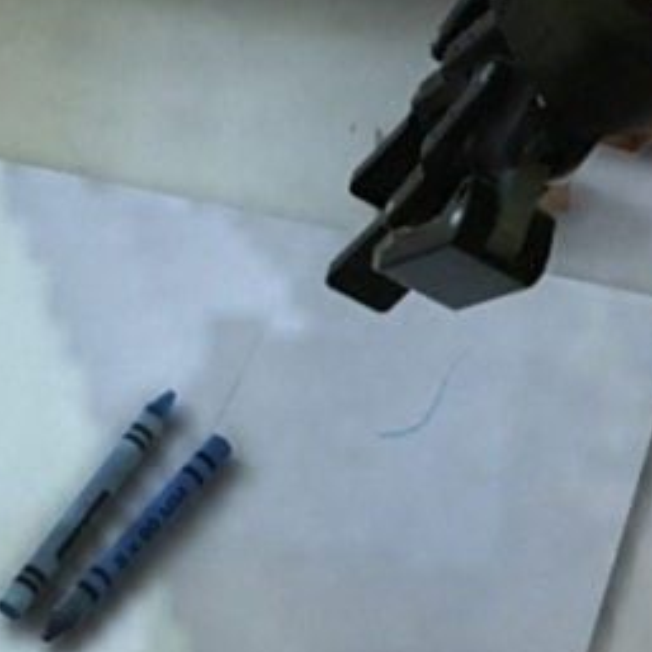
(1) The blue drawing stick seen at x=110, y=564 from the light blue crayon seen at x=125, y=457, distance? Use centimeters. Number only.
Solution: 4.0
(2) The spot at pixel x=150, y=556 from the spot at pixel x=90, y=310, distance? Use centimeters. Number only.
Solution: 9.8
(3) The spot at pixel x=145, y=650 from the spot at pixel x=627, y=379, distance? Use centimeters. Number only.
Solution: 17.6
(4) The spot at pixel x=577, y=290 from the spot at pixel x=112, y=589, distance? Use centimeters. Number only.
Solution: 18.1
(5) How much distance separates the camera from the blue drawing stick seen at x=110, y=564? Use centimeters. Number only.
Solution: 105.1
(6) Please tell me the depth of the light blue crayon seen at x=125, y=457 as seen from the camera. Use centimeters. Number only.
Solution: 107.6
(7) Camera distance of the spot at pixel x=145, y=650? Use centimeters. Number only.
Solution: 104.0
